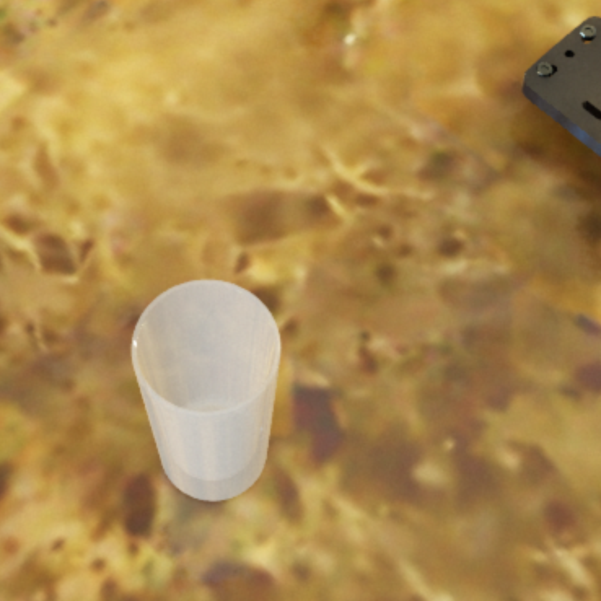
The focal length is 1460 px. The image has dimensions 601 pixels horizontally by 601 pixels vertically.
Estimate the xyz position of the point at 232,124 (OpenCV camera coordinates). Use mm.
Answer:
(-40, -104, 861)

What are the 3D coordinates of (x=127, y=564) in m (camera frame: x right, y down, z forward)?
(-0.088, 0.134, 0.745)

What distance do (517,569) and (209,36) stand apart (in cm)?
36.7

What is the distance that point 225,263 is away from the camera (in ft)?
2.694

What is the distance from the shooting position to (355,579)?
2.446 feet

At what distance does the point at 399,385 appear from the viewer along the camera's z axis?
0.792 metres

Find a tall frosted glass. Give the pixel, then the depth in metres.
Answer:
(206, 370), 0.740 metres

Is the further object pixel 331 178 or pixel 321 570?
pixel 331 178

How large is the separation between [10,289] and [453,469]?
0.262 m

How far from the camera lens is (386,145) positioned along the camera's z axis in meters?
0.858

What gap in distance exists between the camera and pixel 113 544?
0.749 metres

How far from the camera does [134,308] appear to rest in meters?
0.807

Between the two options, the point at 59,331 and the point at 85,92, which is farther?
the point at 85,92

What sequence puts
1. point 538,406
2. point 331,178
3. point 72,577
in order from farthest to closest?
point 331,178 → point 538,406 → point 72,577

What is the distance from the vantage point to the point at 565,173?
0.853m

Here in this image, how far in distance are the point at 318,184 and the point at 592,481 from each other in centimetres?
22.5

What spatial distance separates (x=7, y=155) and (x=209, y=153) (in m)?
0.119

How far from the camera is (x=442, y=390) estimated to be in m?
0.792
